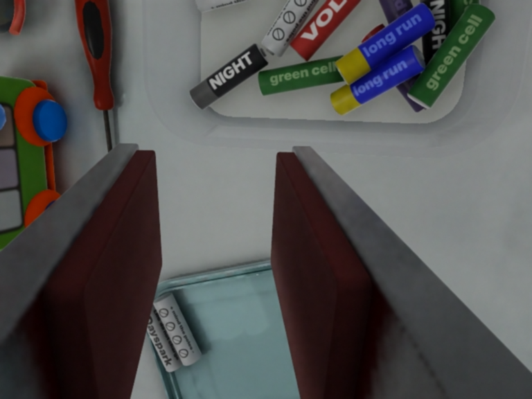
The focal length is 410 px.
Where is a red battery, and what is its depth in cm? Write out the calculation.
Pixel: (333, 18)
Edges: (314, 14), (333, 31)
Apparent size = √((333 − 314)² + (31 − 14)²) = 25 px
Real size ≈ 1.4 cm
Depth = focal length × real size / apparent size = 410 × 1.4 / 25 = 23.0 cm
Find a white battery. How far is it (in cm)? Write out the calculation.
Pixel: (185, 341)
Edges: (161, 295), (194, 362)
Apparent size = √((194 − 161)² + (362 − 295)²) = 75 px
Real size ≈ 5.0 cm
Depth = focal length × real size / apparent size = 410 × 5.0 / 75 = 27.3 cm
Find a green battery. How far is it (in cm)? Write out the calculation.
Pixel: (454, 41)
Edges: (439, 46), (463, 63)
Apparent size = √((463 − 439)² + (63 − 46)²) = 29 px
Real size ≈ 1.4 cm
Depth = focal length × real size / apparent size = 410 × 1.4 / 29 = 19.8 cm
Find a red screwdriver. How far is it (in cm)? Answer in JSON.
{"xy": [98, 11], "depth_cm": 24.5}
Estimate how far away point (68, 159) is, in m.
0.287
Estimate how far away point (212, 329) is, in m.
0.281
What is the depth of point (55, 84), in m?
0.279
